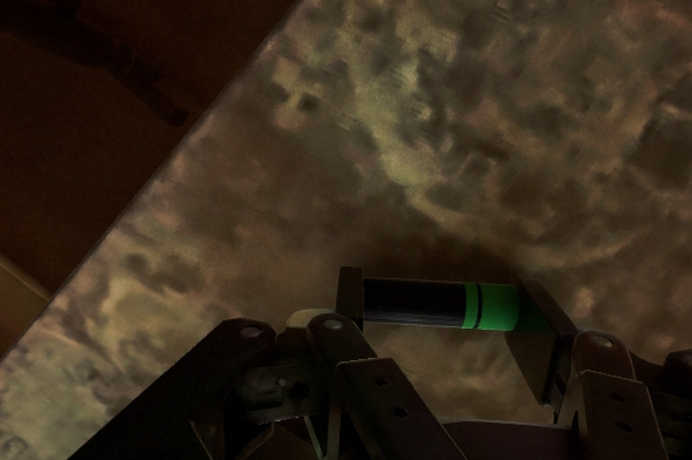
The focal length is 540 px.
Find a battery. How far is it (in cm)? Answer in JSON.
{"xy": [416, 306], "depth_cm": 16.1}
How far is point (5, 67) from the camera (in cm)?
70.6
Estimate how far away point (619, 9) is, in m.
0.148
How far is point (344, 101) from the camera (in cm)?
15.9
